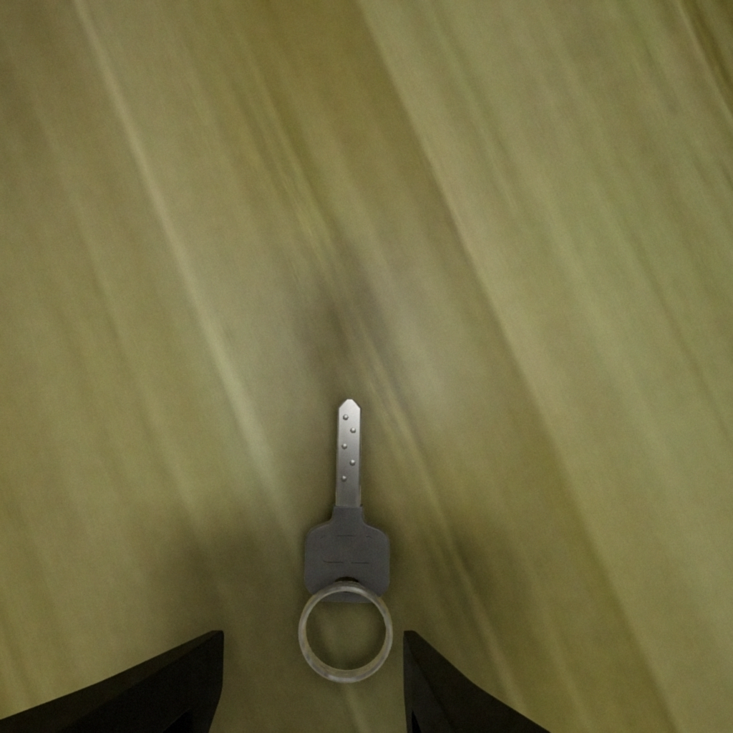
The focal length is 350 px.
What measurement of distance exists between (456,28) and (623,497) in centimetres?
16.3

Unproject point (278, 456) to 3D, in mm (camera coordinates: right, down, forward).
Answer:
(-28, 29, 112)

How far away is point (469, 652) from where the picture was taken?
0.11 m

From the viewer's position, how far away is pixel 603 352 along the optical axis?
0.11 metres

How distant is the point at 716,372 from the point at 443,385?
0.09m

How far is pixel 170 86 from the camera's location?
118 mm

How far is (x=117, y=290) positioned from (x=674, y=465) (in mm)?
188

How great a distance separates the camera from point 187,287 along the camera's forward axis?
4.52 inches

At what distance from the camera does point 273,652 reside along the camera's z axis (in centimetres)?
10.9

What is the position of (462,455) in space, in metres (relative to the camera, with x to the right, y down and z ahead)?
(0.031, 0.028, 0.110)

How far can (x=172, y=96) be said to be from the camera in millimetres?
118

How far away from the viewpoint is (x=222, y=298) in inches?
4.51

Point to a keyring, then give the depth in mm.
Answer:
[332, 547], 106 mm

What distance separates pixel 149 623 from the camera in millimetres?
110

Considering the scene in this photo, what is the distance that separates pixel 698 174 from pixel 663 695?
164 mm
